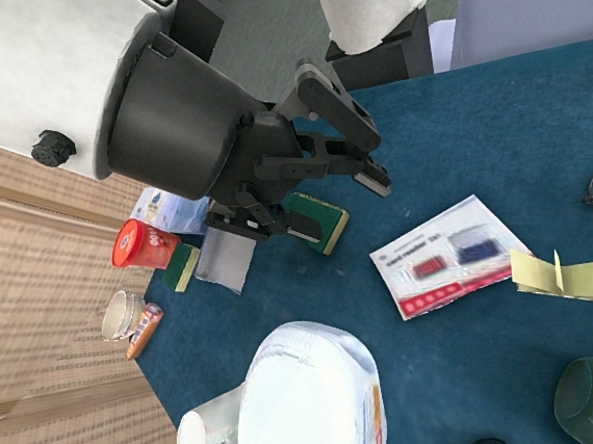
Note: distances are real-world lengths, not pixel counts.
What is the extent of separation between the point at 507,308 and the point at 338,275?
18.1 centimetres

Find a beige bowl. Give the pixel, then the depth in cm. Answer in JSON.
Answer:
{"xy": [126, 321], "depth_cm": 53.4}

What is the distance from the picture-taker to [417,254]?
0.909ft

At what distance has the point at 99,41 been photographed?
3.17 inches

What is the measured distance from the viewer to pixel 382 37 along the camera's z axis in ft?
1.41

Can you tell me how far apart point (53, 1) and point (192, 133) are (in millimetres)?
55

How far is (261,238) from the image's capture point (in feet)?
0.69

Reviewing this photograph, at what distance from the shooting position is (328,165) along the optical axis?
14.6 centimetres

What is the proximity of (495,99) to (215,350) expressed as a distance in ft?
1.90

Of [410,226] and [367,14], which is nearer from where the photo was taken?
[410,226]

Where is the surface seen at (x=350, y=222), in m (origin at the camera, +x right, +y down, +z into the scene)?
(0.081, 0.000, 0.361)

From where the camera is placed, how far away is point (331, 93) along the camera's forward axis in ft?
0.37

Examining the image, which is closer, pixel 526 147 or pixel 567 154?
pixel 567 154

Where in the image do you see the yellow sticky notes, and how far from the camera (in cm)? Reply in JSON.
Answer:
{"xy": [569, 280], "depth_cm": 15.4}

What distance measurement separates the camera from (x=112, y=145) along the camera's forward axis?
0.10m

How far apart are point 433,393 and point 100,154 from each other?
1.125 feet

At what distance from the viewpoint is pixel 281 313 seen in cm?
37.8

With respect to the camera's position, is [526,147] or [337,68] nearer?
[526,147]

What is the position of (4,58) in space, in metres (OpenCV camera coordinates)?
(-0.093, -0.052, 0.071)
